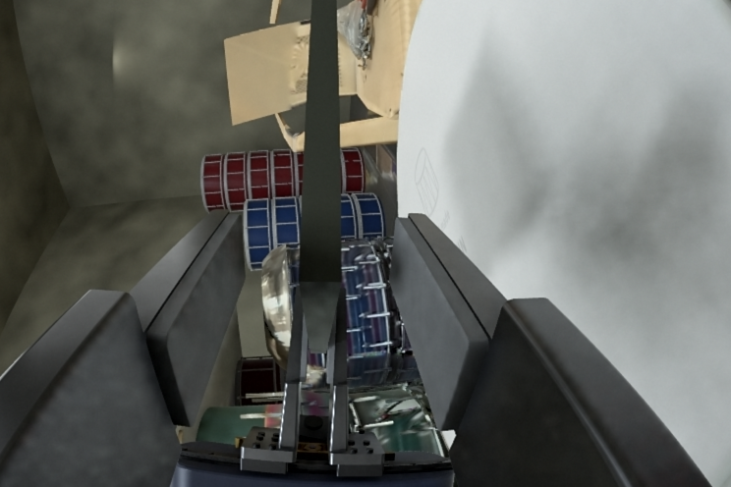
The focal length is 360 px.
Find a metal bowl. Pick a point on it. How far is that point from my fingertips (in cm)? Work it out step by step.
Where the fingertips would meet: pixel (317, 248), depth ≈ 8.8 cm
Metal bowl: pixel (271, 286), depth ≈ 98.4 cm
Ahead = object depth - fingertip depth = 98.4 - 8.8 = 89.6 cm
Right of the fingertips ≈ -12.9 cm
Down from the fingertips ≈ 9.6 cm
Distance = √(ahead² + right² + down²) = √(89.6² + (-12.9)² + 9.6²) = 91.0 cm
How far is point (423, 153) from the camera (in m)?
0.416
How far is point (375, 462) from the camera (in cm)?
15.8
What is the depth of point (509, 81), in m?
0.212
